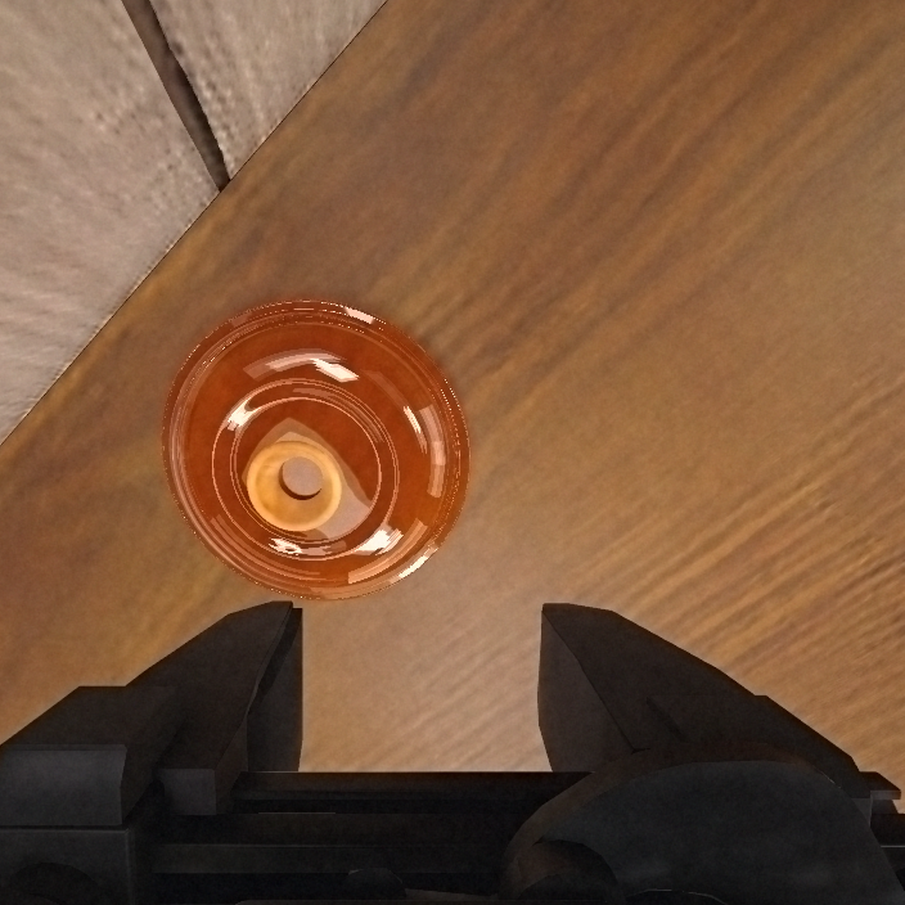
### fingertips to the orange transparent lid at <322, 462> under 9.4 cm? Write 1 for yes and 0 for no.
1

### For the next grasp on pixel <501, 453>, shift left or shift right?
right

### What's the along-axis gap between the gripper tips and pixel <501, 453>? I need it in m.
0.064

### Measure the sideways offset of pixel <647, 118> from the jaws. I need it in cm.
right by 5.4

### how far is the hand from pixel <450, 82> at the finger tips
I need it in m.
0.131

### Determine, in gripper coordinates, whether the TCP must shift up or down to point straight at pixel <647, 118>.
up

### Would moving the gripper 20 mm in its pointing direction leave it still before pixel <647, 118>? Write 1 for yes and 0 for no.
1

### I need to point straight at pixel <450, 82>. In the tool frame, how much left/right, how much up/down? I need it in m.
right by 0.008 and up by 0.122

